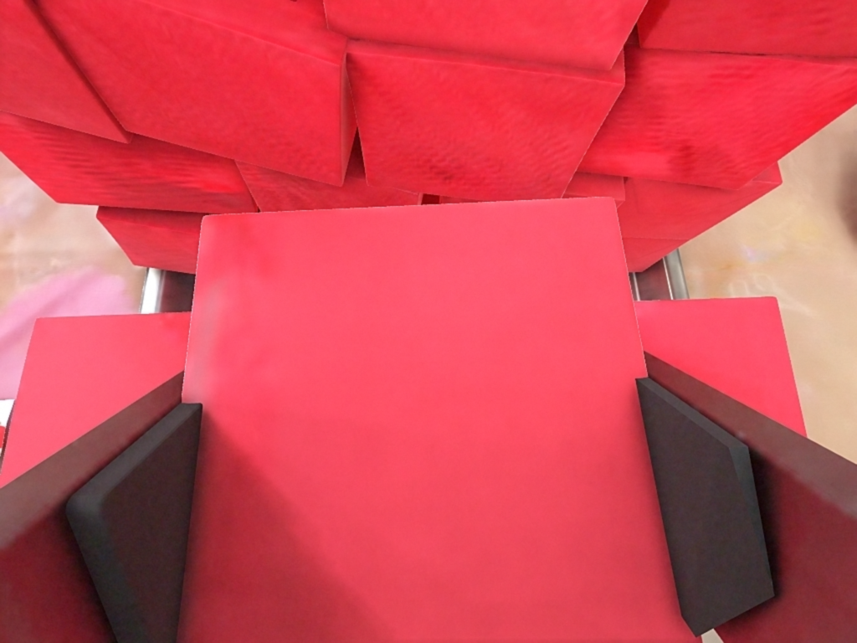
**Question:** which direction should the robot hand go, and how much, to face the red box at 425,141 straight on
I need it in mm.
**Answer:** 3 mm right and 54 mm up.

**Question:** By how much should the gripper move forward to bring its tips level with the red box at 425,141? I need it in mm.
**Answer:** Roughly 46 mm ahead of the tips.

